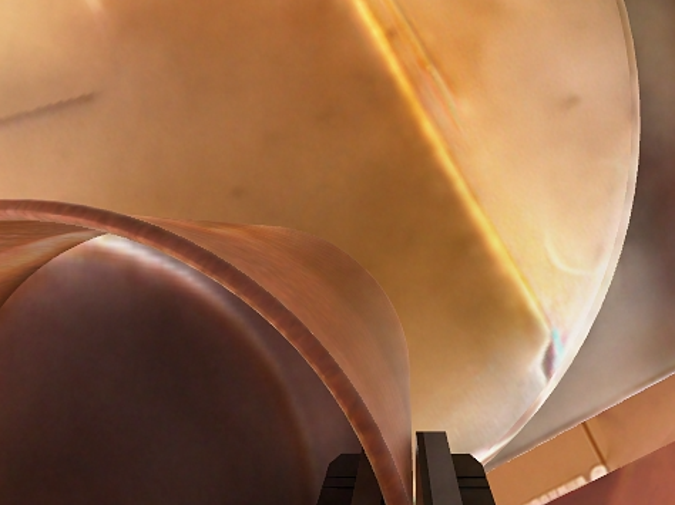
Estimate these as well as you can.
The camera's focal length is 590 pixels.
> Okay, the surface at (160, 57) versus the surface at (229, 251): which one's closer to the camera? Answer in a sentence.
The surface at (229, 251) sits closer.
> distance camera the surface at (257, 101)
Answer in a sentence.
It's about 32.3 cm away.
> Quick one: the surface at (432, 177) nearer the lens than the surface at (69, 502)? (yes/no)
no
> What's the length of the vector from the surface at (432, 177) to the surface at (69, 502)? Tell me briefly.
About 21.8 cm apart.
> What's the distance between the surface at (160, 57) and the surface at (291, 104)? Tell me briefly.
Approximately 7.6 cm.
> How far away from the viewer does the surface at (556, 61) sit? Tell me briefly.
Around 30.0 cm.
